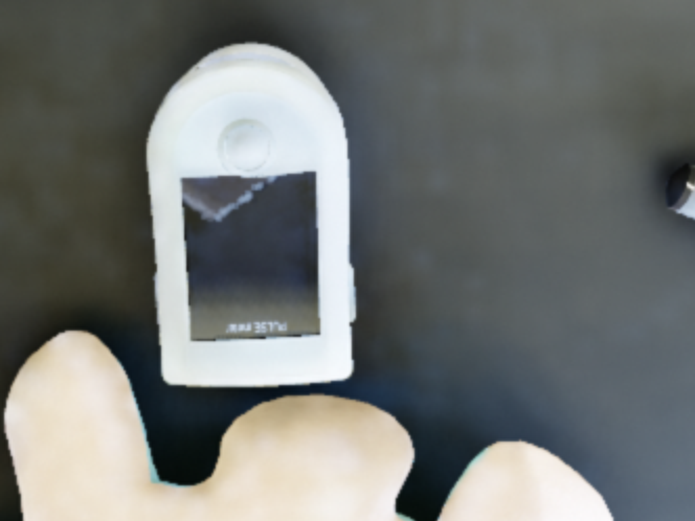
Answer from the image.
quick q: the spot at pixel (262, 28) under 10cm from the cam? No
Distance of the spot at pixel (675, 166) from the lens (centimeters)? 26.5cm.
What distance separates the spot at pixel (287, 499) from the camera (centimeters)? Roughly 23.9cm.
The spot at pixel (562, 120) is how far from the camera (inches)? Depth: 10.3in.
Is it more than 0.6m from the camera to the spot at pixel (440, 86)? No
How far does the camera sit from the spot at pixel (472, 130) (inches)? 10.3in from the camera.
